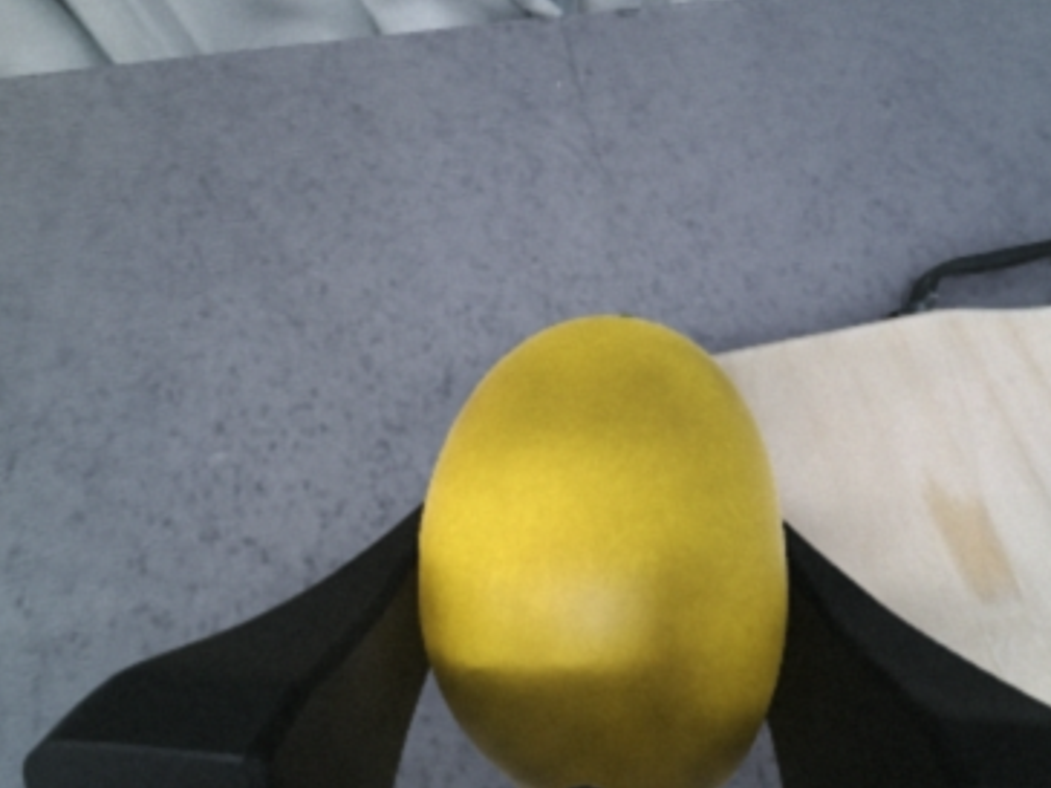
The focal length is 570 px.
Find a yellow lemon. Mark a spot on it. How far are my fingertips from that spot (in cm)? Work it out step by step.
Where the fingertips would meet: pixel (598, 533), depth ≈ 12.5 cm
Yellow lemon: pixel (541, 648), depth ≈ 7.3 cm
Ahead = object depth − fingertip depth = 7.3 − 12.5 = -5.2 cm
Right of the fingertips ≈ -0.9 cm
Down from the fingertips ≈ 0.2 cm
Straight-line distance = √(ahead² + right² + down²) = √((-5.2)² + (-0.9)² + 0.2²) = 5.3 cm
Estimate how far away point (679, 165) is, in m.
0.24
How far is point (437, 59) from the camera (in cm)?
26.3
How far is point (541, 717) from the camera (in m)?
0.07
